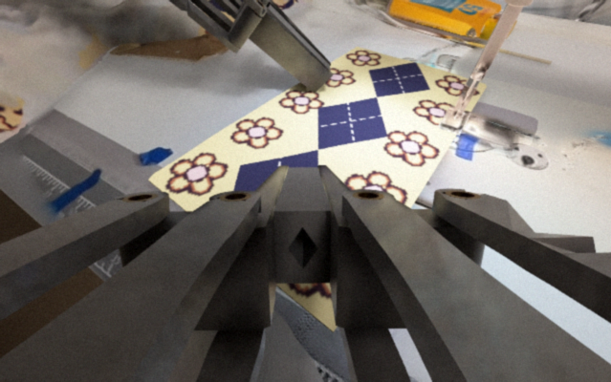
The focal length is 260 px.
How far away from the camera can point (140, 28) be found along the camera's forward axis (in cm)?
26.2

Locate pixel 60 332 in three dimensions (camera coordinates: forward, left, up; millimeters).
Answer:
(17, 17, -10)

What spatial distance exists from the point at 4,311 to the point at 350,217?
0.137 feet

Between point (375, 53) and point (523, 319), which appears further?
point (375, 53)

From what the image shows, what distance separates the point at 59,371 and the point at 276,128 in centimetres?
17.3

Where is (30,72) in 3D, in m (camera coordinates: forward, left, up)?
(0.185, 0.199, 0.086)

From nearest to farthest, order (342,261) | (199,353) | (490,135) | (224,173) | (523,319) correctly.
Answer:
1. (523,319)
2. (342,261)
3. (199,353)
4. (224,173)
5. (490,135)

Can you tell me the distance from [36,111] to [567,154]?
0.366 metres

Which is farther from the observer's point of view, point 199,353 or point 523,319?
point 199,353

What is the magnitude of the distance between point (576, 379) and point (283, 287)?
4.02 inches

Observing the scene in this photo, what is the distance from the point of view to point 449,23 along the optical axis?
0.280 m

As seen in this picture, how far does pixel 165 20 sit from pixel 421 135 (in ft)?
0.902

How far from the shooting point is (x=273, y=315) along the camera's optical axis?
0.100 m

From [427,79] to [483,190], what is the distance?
0.124 metres

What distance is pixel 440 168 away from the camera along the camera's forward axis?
157 mm

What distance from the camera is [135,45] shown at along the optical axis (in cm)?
26.7

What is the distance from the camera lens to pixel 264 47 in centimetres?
17.8

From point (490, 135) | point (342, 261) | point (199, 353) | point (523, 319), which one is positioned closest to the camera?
point (523, 319)

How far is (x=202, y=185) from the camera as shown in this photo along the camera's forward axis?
0.144 meters

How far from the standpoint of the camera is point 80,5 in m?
0.242

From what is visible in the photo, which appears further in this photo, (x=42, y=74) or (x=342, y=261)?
(x=42, y=74)

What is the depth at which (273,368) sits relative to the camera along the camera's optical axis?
0.087 meters

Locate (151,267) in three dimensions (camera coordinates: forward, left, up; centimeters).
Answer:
(2.5, 1.5, -0.8)
